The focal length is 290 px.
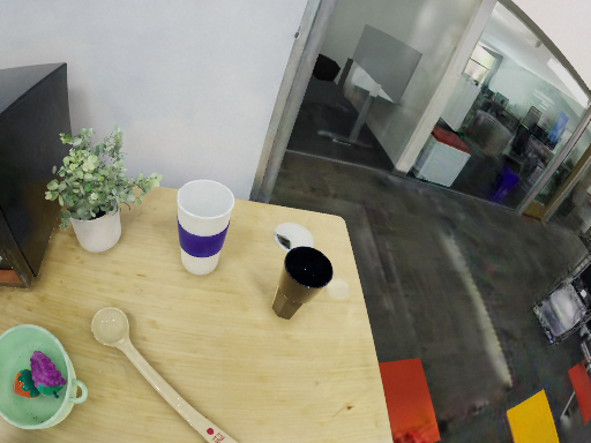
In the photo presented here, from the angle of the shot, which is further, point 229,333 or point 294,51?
point 294,51

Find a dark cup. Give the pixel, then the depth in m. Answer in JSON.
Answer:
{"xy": [307, 264], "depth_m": 0.473}

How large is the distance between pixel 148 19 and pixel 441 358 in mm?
1967

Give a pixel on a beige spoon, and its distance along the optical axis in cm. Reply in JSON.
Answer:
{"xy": [110, 327], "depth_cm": 37.3}

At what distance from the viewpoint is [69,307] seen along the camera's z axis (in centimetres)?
36.8

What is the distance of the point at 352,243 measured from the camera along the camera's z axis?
1.916 metres

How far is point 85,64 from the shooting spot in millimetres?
439

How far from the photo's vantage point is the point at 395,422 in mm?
1115

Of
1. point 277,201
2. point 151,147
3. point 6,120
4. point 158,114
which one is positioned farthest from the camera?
point 277,201

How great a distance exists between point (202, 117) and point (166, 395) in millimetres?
534

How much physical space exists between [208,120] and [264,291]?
0.380 m

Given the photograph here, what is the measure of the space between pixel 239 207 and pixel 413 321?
4.662 feet

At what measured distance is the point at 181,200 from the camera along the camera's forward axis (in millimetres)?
428

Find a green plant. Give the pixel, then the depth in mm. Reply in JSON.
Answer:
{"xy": [90, 223], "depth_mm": 400}

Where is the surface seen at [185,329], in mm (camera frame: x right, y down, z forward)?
(-178, 174, 423)

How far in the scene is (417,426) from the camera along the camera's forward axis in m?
1.116

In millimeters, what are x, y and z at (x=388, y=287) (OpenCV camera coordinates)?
(585, 418, 1731)

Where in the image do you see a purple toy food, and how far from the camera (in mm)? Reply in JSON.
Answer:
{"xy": [43, 377], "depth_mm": 243}

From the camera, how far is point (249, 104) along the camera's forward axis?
57.7 centimetres

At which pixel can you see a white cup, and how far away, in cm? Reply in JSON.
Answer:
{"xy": [203, 226], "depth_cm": 40.0}

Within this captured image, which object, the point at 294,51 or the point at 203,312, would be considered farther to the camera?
the point at 294,51

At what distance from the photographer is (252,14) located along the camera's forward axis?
17.56 inches
